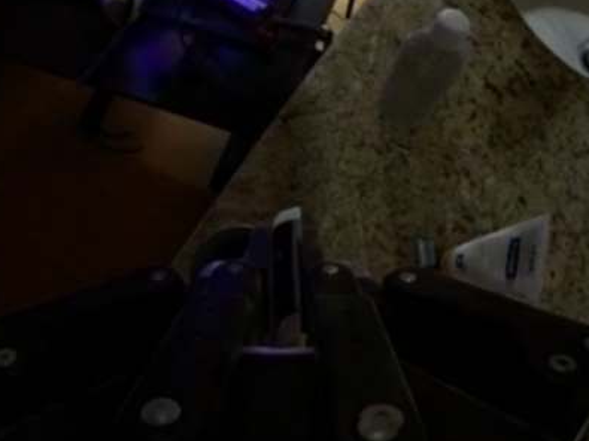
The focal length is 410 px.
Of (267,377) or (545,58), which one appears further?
(545,58)

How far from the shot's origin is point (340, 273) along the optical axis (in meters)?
0.099

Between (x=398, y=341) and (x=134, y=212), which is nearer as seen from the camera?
(x=398, y=341)

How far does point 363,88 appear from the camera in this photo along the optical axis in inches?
16.89

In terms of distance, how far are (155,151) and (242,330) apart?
133.8 centimetres

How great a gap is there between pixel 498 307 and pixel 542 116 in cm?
45.7

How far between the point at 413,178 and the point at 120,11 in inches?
19.09

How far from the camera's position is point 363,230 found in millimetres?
406

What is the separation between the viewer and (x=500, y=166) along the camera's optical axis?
418 mm

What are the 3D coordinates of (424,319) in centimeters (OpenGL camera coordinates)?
(3.1, -2.4, -9.4)

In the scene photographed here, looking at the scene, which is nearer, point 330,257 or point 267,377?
point 267,377

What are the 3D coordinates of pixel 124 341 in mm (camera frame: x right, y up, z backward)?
(-42, -31, -94)

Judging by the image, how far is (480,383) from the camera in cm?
8.2

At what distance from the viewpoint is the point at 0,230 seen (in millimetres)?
1255

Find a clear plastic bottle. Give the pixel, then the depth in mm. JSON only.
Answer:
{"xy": [406, 78], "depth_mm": 327}

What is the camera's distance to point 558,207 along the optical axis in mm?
411

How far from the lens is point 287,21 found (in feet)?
1.772

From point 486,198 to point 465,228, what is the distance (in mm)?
42
